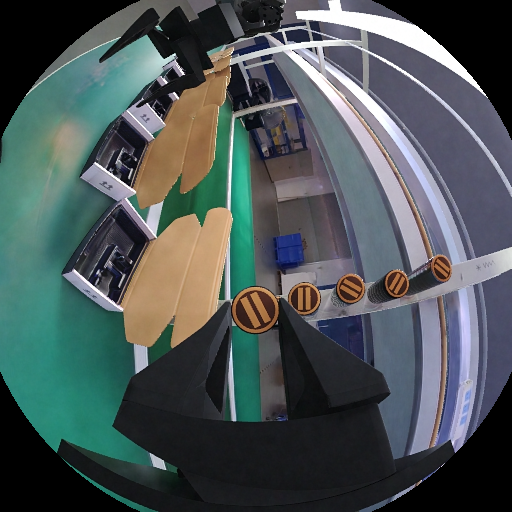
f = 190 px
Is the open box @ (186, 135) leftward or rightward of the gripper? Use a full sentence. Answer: For alignment with the open box @ (186, 135), the direction of travel is left.
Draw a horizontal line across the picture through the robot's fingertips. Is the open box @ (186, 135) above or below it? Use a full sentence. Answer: The open box @ (186, 135) appears above the robot's fingertips in the picture.
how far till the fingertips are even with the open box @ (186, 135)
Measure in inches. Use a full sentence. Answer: In the pointing direction, the distance still to close between the jaws and the open box @ (186, 135) is 12.5 inches.
